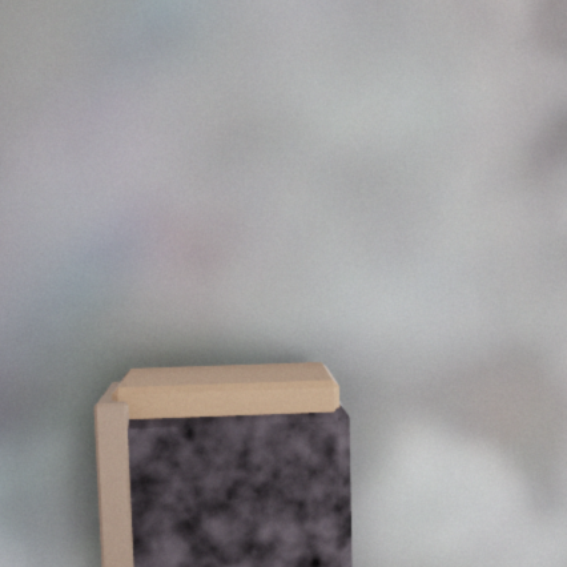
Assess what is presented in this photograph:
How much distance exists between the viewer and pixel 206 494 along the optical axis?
134 millimetres

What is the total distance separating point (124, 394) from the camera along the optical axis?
133mm

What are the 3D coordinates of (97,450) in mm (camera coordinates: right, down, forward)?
(-28, 25, 132)

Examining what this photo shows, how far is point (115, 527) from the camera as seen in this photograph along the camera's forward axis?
133 mm

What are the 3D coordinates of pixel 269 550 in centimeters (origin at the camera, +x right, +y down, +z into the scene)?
(-0.2, 4.1, 13.5)

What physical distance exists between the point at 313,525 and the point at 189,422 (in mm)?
25

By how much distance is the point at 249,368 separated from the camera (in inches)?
5.87

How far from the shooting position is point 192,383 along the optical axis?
5.33 inches

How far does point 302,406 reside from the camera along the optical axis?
135mm

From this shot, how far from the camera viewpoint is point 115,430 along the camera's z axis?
0.432ft

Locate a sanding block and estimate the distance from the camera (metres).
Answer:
(222,457), 0.133 metres

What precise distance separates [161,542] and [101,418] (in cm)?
2.1

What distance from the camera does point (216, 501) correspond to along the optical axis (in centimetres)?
13.4
